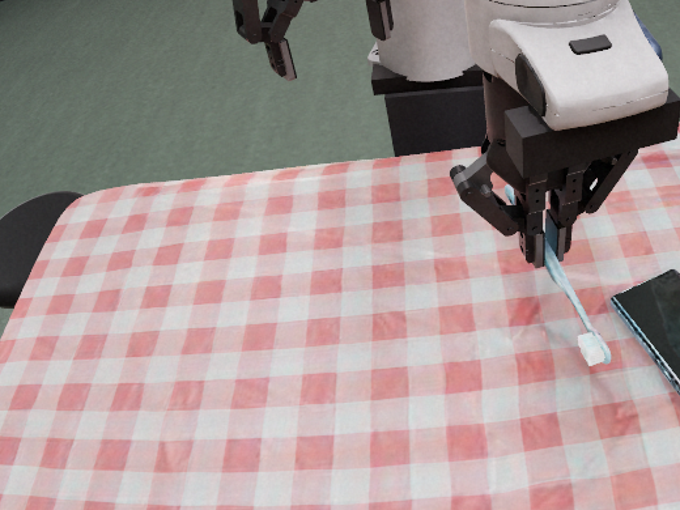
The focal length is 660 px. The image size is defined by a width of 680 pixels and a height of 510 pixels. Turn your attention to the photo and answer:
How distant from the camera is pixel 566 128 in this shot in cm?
29.1

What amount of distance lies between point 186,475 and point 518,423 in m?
0.271

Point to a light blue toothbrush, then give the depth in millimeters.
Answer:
[594, 347], 397 millimeters

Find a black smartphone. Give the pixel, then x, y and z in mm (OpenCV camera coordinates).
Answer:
(657,309), at (272, 50, 524)

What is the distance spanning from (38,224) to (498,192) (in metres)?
0.938

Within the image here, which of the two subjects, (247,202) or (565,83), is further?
(247,202)

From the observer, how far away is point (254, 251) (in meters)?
0.693

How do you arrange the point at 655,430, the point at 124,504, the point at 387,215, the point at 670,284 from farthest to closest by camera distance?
the point at 387,215 > the point at 670,284 > the point at 124,504 > the point at 655,430

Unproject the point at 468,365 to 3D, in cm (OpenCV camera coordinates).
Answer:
(10.7, 9.3, 54.1)

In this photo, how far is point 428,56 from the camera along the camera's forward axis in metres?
0.816

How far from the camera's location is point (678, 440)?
447 mm

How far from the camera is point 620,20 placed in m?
0.296

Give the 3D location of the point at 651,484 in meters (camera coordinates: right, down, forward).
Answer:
(0.225, 0.172, 0.428)

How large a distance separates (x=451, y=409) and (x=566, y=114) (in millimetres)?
298

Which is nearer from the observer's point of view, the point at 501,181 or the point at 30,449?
the point at 30,449

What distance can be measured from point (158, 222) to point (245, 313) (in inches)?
7.86

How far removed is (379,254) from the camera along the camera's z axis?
654mm

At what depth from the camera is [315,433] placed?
524 mm

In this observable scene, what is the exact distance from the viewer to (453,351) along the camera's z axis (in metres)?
0.554
